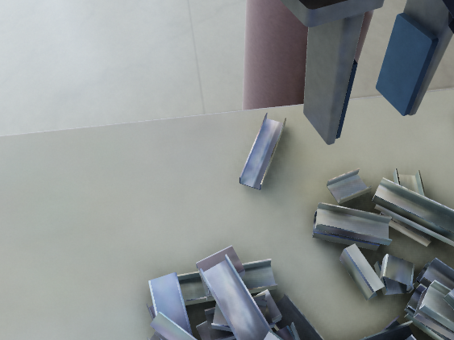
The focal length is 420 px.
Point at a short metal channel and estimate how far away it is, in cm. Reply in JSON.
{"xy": [348, 180], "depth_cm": 23.6}
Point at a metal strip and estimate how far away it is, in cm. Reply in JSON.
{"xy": [242, 324], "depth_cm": 16.7}
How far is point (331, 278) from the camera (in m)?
0.203
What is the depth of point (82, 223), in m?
0.224
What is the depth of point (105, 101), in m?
1.303
